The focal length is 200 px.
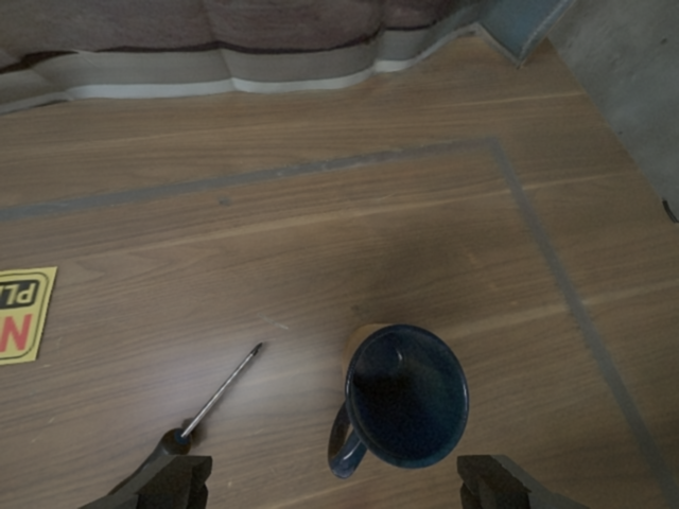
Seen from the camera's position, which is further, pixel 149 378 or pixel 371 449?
pixel 149 378

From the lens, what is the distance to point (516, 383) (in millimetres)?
233

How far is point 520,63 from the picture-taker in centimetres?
37.9

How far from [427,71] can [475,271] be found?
14.51 inches

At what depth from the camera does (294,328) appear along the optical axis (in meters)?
0.237

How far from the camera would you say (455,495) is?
201 mm

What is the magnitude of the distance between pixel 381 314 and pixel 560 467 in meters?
0.235

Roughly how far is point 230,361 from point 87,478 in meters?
0.151

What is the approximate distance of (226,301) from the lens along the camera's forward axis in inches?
9.48

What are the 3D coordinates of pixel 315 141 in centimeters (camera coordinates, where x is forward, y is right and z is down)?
(31.3, -3.6, -17.3)

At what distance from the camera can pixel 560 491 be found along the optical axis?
0.207 meters

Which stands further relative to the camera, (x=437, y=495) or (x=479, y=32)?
(x=479, y=32)

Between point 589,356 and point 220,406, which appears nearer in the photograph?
point 220,406

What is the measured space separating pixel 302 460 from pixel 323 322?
0.428ft

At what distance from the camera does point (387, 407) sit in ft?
0.615

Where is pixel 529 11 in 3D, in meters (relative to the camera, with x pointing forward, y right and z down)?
(0.336, 0.312, -0.399)

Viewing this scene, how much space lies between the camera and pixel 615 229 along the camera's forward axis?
0.297 meters

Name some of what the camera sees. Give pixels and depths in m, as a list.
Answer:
- dark blue cup (403, 363): 0.224 m
